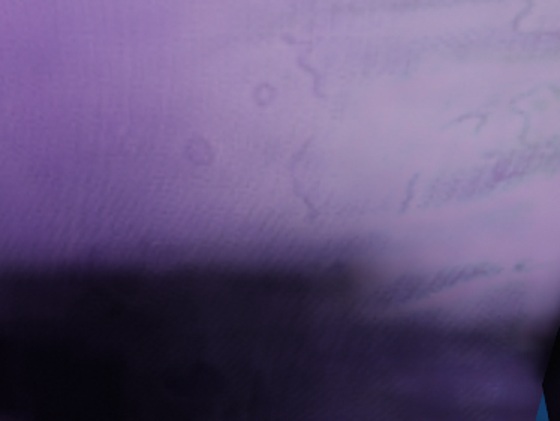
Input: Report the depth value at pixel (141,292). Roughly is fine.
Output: 12 centimetres
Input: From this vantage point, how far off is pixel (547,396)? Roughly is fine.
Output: 13 centimetres
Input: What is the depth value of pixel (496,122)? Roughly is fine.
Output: 11 centimetres
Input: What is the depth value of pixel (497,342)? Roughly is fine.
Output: 13 centimetres
